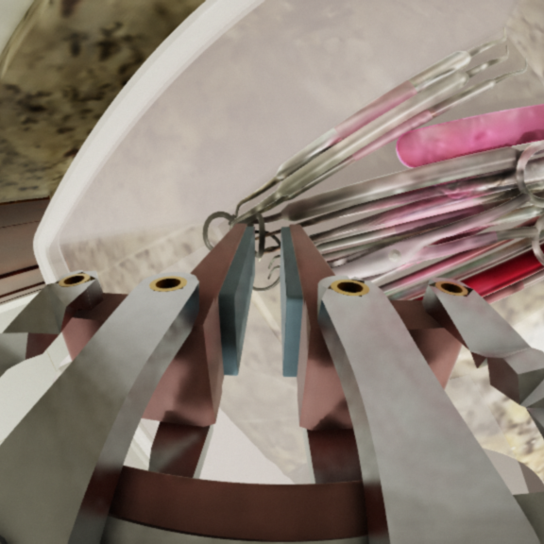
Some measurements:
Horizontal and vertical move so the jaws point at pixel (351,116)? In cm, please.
3.1 cm to the right, then 5.2 cm up

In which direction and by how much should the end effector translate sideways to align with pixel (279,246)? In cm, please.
0.4 cm to the right

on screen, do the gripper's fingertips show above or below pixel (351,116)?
below

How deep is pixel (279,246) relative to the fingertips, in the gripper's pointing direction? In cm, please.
1.1 cm

